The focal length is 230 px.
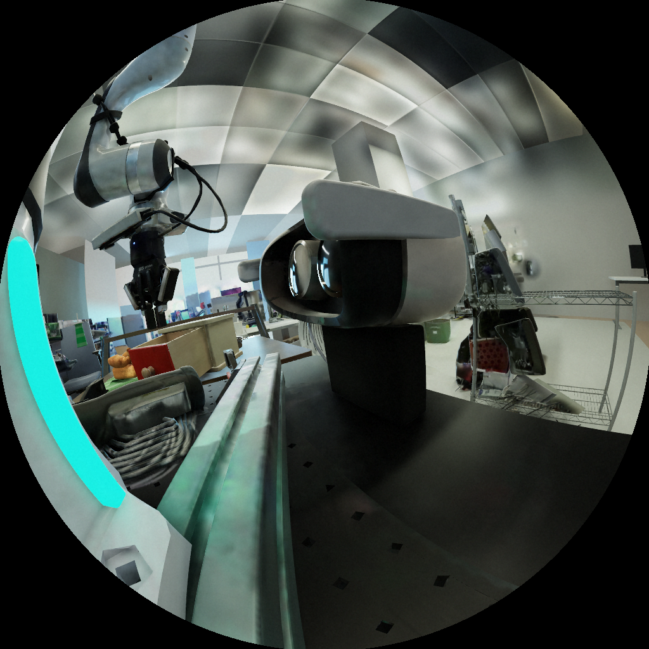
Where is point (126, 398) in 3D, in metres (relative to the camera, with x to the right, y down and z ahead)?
(-0.169, 0.064, 0.132)

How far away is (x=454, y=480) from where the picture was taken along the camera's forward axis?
0.091 m

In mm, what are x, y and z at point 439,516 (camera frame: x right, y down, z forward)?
(56, 93, 70)

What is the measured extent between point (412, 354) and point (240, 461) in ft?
0.429

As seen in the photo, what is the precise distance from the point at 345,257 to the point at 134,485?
19.4 centimetres

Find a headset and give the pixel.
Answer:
[364,281]

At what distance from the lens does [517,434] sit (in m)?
0.103

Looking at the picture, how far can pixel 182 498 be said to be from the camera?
4.9 centimetres

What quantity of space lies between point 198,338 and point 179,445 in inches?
12.03

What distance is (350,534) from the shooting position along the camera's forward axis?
2.56 inches

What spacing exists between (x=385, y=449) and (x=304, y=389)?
0.151 metres

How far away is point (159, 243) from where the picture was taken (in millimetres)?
308

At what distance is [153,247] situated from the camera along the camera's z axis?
298mm

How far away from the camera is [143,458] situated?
0.105 meters

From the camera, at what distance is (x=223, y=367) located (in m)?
0.445

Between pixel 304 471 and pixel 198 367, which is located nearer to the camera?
pixel 304 471

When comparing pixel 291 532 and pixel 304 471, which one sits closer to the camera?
pixel 291 532

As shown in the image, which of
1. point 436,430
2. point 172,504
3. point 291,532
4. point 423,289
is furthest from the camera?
point 436,430
